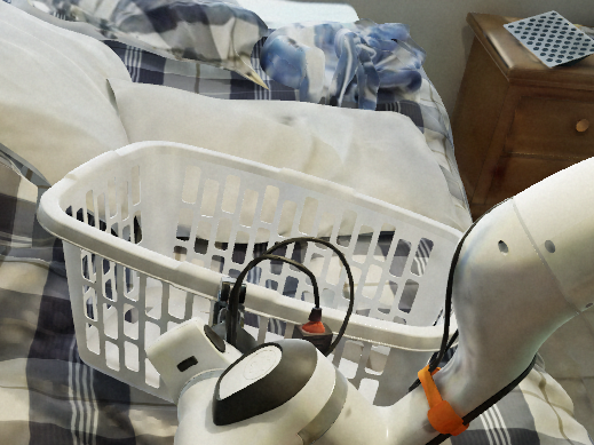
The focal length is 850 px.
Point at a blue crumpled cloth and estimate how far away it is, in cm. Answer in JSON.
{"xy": [317, 55], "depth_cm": 204.4}
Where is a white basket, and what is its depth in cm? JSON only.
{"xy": [180, 280], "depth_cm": 102.4}
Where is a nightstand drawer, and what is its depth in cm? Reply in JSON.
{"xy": [527, 119], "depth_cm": 278.3}
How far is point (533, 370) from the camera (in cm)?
144.9
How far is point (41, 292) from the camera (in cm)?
136.1
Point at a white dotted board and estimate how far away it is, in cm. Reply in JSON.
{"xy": [549, 61], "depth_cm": 268.8}
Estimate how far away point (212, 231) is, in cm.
141.3
